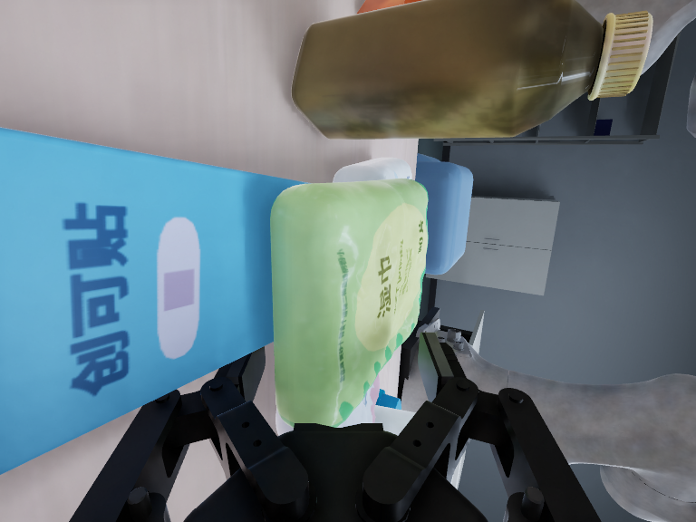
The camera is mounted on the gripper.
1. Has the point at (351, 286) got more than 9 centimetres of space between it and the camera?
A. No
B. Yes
B. Yes
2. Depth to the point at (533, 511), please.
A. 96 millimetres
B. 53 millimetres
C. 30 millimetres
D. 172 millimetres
A. 96 millimetres
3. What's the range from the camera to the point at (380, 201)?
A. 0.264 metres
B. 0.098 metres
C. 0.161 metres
C. 0.161 metres
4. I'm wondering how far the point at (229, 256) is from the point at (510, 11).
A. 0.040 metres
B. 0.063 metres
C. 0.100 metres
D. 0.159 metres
D. 0.159 metres
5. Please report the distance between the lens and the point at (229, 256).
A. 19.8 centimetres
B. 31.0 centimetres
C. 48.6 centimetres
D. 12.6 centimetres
D. 12.6 centimetres
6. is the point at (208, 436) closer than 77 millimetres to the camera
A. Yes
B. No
B. No
